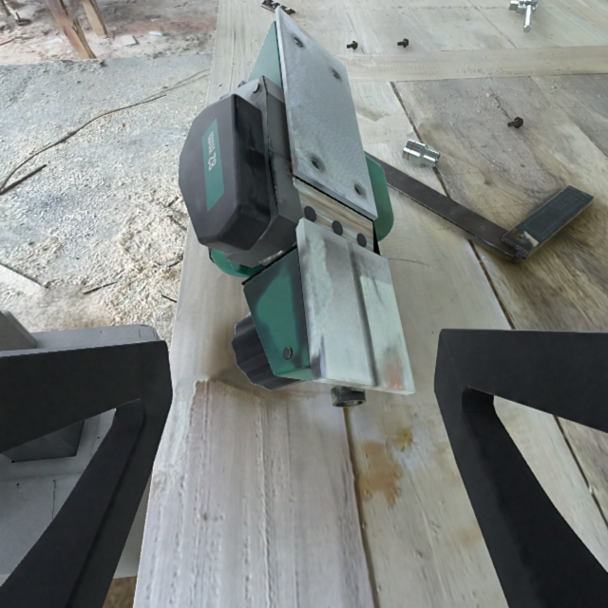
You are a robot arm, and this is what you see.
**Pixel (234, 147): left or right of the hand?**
left

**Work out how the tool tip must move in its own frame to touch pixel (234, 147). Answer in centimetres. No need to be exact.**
4 cm to the left; 5 cm up; 15 cm forward

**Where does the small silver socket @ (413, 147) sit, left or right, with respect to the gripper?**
right

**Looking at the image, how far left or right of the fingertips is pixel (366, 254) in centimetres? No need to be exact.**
4 cm to the right

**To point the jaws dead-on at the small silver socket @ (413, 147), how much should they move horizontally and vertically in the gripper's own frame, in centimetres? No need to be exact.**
12 cm to the right; 6 cm up

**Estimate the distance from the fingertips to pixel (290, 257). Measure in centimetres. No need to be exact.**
13 cm

